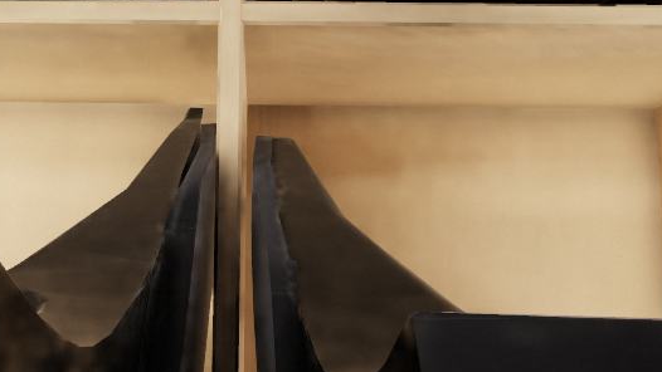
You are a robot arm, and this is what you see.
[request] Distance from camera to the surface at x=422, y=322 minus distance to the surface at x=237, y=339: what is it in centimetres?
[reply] about -9cm
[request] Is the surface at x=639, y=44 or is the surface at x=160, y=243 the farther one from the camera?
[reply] the surface at x=639, y=44
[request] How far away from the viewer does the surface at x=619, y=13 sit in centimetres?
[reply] about 13cm
